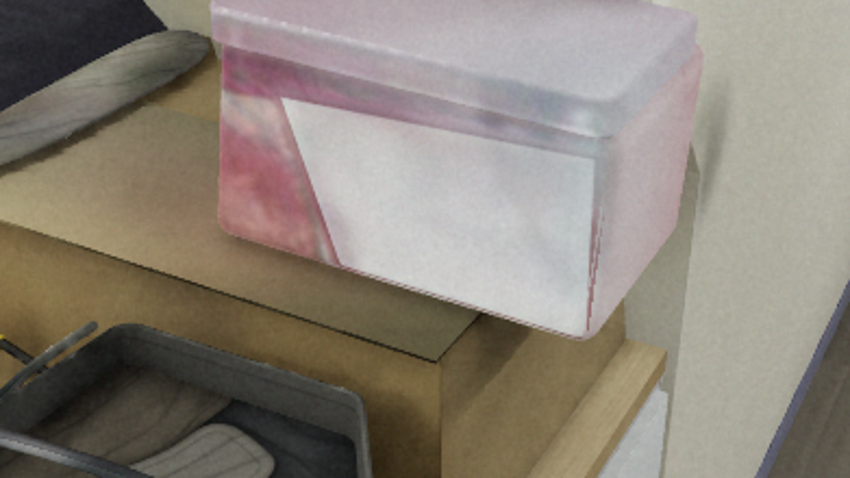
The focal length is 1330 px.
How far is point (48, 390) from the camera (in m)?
1.25
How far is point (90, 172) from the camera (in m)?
1.54
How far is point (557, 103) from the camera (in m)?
1.16
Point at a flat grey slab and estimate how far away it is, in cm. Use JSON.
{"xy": [75, 92], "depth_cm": 169.3}
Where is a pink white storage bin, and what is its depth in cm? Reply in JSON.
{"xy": [525, 227], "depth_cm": 125.0}
